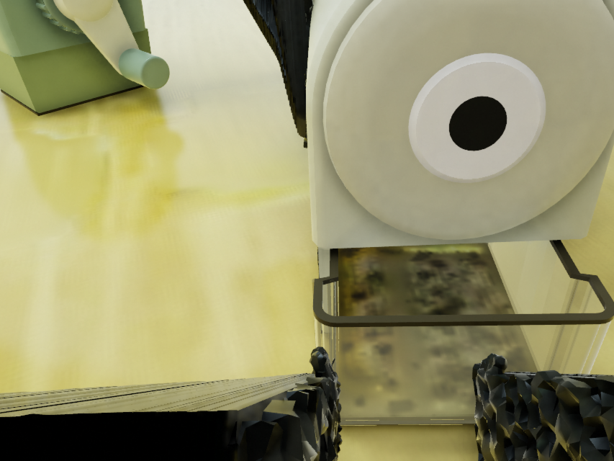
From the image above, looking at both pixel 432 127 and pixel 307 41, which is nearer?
pixel 432 127

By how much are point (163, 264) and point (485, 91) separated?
9.8cm

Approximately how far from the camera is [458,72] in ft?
0.238

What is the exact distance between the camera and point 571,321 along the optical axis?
0.079 m

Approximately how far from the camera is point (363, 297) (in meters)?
0.124

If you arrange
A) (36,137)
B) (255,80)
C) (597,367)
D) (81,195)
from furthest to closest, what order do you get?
(255,80) → (36,137) → (81,195) → (597,367)

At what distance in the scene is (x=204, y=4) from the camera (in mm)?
427

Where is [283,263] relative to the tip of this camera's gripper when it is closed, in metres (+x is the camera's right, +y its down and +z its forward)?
(-0.021, -0.020, 0.059)

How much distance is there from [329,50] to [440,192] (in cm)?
2.8

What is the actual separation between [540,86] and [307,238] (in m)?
0.086

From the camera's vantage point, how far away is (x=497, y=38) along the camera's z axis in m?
0.071

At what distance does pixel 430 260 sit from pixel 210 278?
0.183ft

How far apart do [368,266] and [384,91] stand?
6.5cm

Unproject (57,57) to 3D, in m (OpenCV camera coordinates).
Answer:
(-0.106, -0.074, 0.233)

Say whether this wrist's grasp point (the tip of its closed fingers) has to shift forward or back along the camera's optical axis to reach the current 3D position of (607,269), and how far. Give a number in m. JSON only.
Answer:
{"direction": "forward", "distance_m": 0.050}

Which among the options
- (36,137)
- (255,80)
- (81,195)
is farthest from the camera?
(255,80)

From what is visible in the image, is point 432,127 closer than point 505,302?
Yes

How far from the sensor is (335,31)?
0.074m

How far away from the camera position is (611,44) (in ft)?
0.235

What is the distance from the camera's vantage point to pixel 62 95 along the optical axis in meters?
0.240

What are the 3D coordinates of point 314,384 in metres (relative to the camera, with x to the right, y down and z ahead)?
(0.001, 0.013, 0.045)

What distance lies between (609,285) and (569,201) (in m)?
0.052

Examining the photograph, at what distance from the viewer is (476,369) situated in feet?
0.258

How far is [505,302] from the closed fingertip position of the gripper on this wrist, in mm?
50

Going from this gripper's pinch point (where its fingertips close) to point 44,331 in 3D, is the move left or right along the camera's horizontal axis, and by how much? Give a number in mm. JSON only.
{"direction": "left", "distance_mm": 74}

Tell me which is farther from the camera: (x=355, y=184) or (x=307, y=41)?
(x=307, y=41)

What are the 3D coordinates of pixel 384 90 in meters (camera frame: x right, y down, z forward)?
(0.011, -0.020, 0.075)
